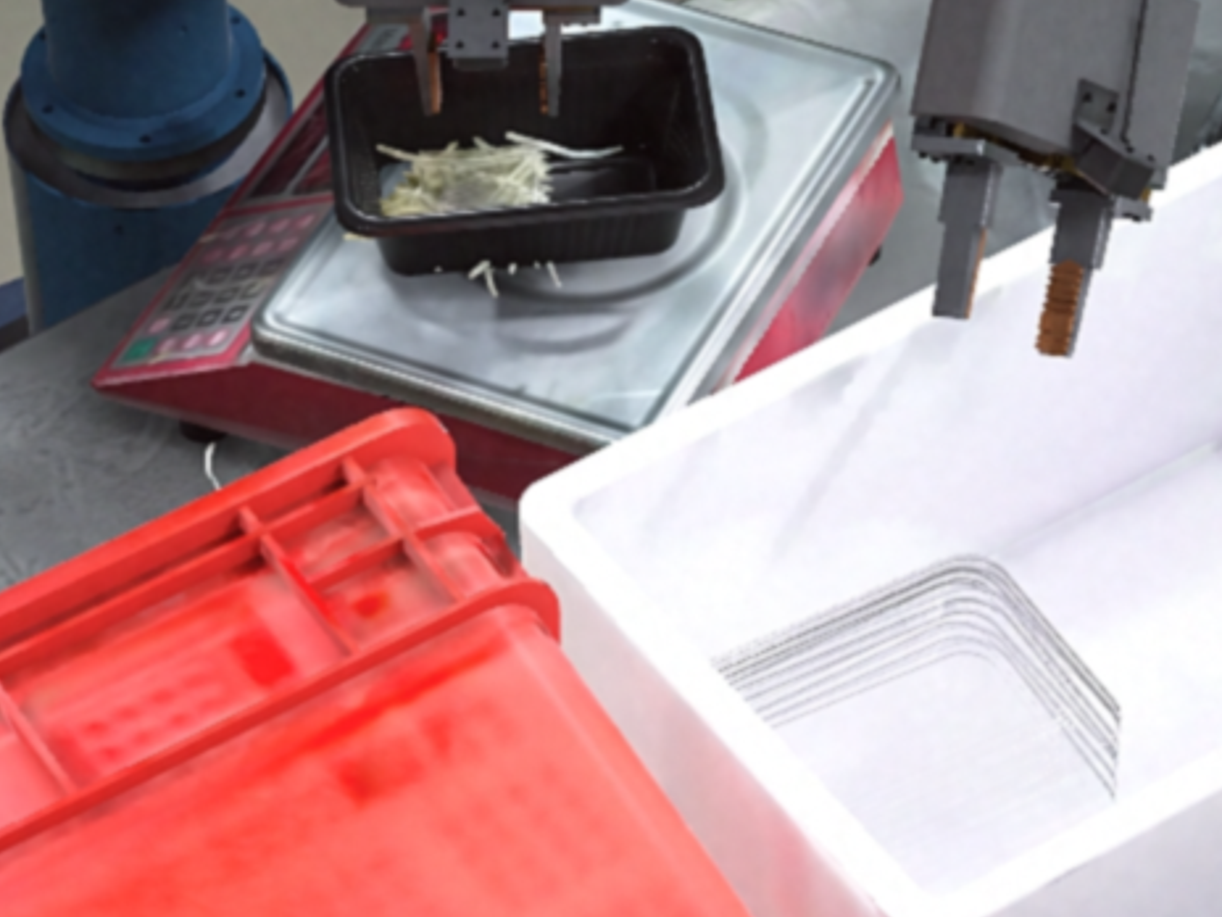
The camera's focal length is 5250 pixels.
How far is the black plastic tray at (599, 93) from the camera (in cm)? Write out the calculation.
Physical size ~ 18.3 cm
Edge pixels: (332, 170), (718, 135)
Apparent size = sqrt((718 - 332)**2 + (170 - 135)**2) = 388 px
Depth = focal length * physical size / apparent size = 5250 * 18.3 / 388 = 247.6 cm
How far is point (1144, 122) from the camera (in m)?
2.24
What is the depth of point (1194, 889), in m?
2.17
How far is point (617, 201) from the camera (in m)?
2.45
